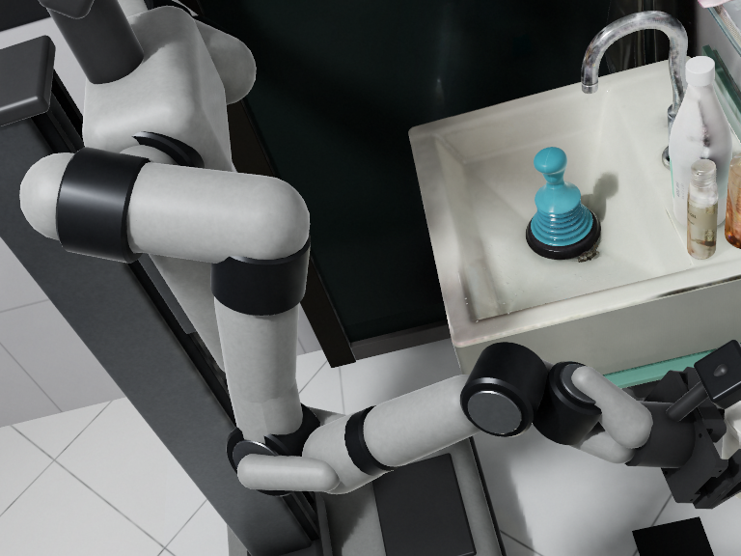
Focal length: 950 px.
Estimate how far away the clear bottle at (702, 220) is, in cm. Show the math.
Actual size ≈ 3.1 cm
Edges: (686, 220), (716, 220)
Size in pixels = 716 - 686 = 30 px
Depth = focal length × actual size / size in pixels = 950 × 3.1 / 30 = 98.2 cm
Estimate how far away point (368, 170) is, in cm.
176.4
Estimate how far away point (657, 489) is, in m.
1.787
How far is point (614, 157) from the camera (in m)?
1.295
